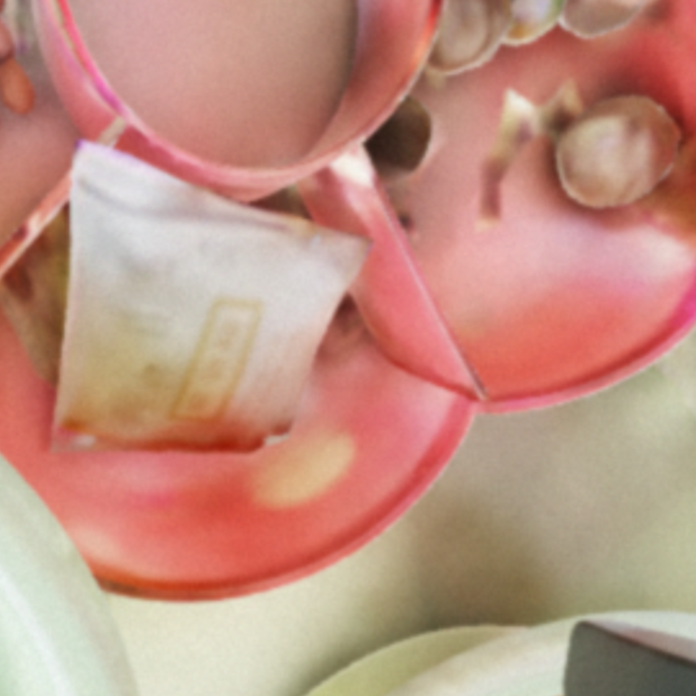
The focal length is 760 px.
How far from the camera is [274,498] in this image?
8.25 inches

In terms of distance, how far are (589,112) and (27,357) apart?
0.17 metres

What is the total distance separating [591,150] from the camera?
23.3cm

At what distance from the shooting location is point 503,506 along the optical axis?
269 mm

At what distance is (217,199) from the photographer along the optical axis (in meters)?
0.17

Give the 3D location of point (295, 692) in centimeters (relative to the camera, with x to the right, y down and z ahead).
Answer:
(-1.9, 11.6, 24.4)

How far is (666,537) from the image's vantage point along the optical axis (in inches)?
11.79

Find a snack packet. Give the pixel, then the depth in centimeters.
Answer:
(189, 326), 18.0 centimeters

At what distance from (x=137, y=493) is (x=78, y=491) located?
0.02 metres

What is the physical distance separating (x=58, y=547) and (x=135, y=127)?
8.8 centimetres

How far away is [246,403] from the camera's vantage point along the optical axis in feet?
0.66

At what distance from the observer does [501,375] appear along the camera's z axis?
0.22 metres

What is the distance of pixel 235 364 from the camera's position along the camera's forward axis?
0.625ft

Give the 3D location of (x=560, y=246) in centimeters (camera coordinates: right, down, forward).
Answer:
(6.0, -2.8, 25.3)
